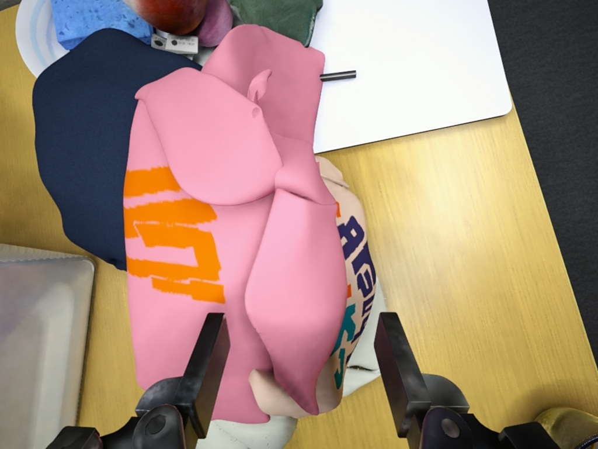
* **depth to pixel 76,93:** 22.6 cm.
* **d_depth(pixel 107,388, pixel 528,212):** 4.6 cm.
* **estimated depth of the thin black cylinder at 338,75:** 27.4 cm.
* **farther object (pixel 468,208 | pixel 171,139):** Pixel 468,208.
